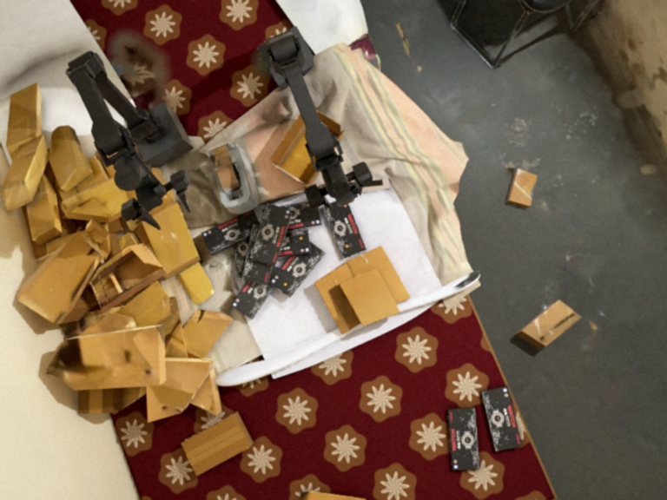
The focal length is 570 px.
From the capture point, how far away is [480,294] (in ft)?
7.365

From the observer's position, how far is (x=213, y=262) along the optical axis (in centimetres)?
184.7

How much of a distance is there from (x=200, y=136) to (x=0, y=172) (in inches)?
25.34

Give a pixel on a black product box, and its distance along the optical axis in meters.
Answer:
(354, 240), 1.792 meters

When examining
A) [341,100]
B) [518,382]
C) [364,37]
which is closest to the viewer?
[341,100]

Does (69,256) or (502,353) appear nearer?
(69,256)

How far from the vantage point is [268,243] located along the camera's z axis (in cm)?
175.2

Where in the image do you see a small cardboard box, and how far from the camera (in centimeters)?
(201, 287), 182.8 centimeters

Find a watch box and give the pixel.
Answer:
(289, 273)

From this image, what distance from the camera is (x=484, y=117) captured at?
7.550ft

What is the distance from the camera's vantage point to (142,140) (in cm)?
178.4

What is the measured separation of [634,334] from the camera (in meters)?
2.182

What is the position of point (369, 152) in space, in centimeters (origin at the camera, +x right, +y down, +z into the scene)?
(11.2, -30.5, 177.3)

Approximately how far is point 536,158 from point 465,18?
2.127ft

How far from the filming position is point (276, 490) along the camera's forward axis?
1.782 meters

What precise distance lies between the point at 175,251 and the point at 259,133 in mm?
457

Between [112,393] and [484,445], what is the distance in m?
1.135

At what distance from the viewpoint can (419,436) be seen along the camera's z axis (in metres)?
1.758

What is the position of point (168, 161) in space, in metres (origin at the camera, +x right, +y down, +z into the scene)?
(-0.542, -0.290, 1.873)

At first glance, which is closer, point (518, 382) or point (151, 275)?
point (151, 275)
